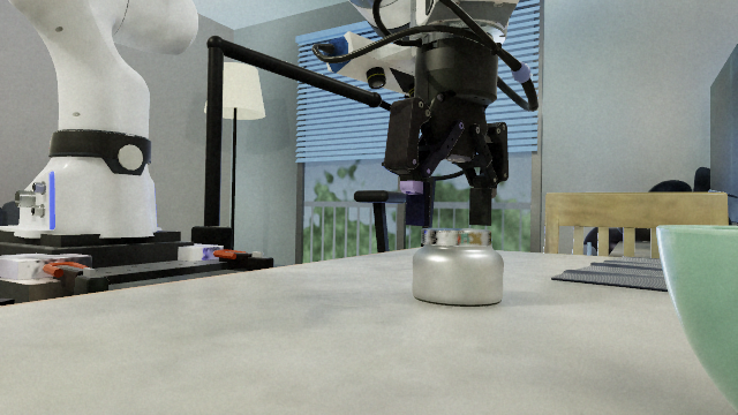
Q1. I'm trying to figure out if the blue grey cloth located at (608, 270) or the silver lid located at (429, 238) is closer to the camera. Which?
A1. The silver lid.

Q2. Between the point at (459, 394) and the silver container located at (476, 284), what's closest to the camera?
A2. The point at (459, 394).

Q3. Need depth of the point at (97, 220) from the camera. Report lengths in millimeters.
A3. 593 millimeters.

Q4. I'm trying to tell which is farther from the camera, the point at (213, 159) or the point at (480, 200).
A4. The point at (213, 159).

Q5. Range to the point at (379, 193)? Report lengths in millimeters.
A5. 2063 millimeters.

